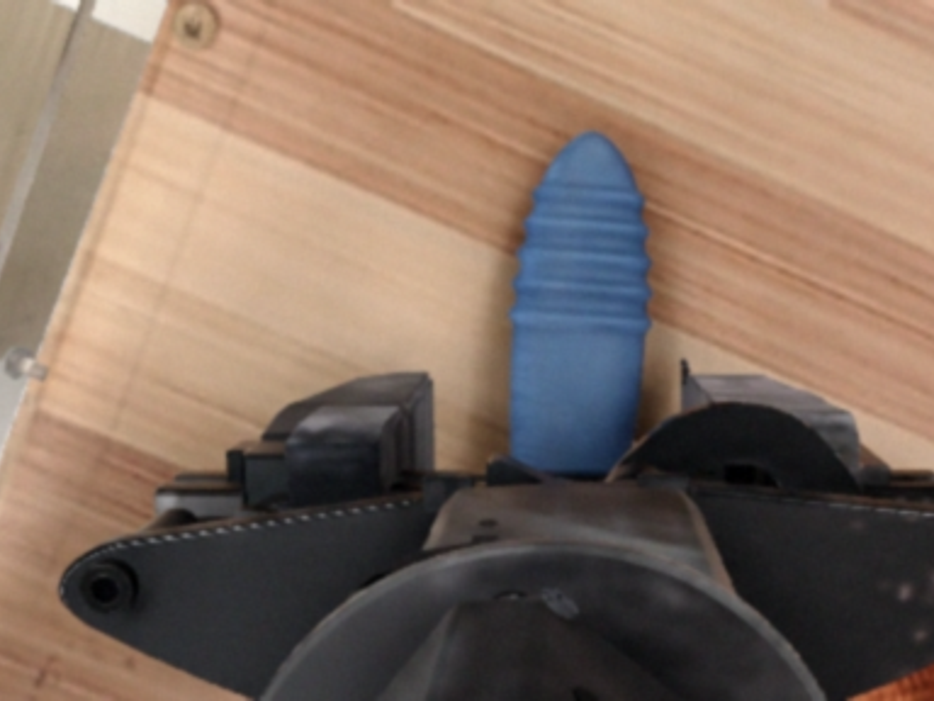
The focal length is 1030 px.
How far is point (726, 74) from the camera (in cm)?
17.5
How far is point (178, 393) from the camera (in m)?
0.184
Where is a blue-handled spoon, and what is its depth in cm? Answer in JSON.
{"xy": [555, 283], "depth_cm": 16.6}
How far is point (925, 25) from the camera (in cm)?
17.4
